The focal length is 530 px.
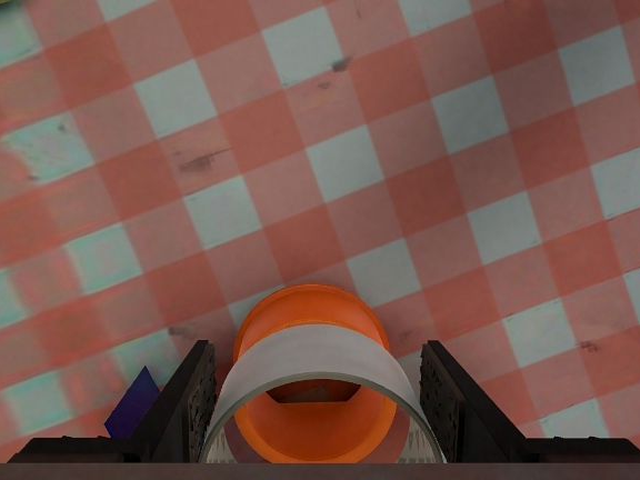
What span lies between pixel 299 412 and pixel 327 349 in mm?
110

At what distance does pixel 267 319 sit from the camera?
0.790 feet

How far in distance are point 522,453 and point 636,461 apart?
0.02 m

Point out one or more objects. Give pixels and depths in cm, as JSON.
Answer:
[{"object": "small white tape roll", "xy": [383, 376], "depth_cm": 17.3}]

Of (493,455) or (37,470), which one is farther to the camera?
(493,455)

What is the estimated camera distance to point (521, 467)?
0.10 metres

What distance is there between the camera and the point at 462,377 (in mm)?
164

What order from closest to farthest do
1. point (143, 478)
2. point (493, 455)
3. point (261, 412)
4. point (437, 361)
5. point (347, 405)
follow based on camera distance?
1. point (143, 478)
2. point (493, 455)
3. point (437, 361)
4. point (261, 412)
5. point (347, 405)

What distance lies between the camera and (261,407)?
0.838 ft

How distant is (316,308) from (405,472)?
0.451 feet

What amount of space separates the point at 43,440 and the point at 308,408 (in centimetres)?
17.6

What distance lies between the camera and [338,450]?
23.9cm

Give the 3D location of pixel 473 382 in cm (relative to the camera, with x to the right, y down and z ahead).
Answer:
(4.6, 4.3, 16.1)

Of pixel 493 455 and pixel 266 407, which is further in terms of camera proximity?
pixel 266 407

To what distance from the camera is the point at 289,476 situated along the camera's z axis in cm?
9.9

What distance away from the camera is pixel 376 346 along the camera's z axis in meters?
0.20

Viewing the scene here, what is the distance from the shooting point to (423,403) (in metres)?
0.19

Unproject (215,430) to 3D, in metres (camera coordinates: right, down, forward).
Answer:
(-0.033, 0.060, 0.164)
